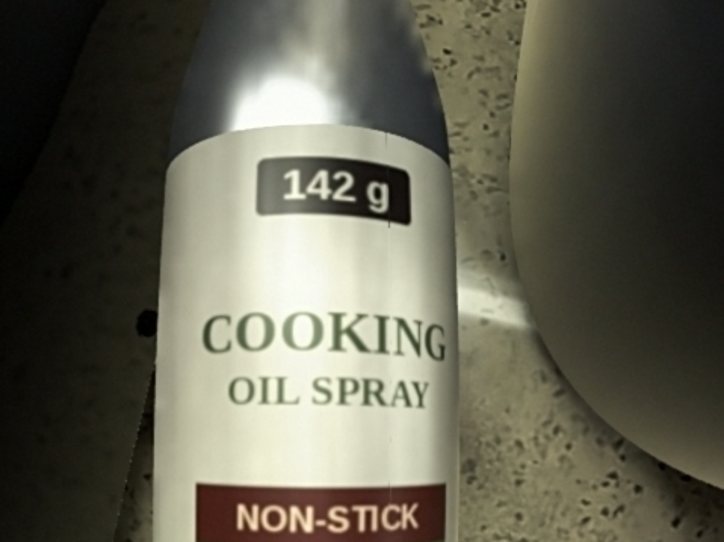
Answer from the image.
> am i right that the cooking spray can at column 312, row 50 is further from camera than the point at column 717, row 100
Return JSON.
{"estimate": true}
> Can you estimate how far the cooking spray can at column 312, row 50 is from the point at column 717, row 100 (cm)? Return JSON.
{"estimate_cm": 6.3}
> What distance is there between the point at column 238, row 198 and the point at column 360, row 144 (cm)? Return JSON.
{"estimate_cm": 2.0}
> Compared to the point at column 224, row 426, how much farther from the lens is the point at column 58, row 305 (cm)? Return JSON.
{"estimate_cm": 4.0}
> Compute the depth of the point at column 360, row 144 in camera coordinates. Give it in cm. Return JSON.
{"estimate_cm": 10.7}
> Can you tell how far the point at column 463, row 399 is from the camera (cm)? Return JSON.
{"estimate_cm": 20.8}
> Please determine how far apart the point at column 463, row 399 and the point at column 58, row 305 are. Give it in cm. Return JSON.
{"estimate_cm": 12.2}
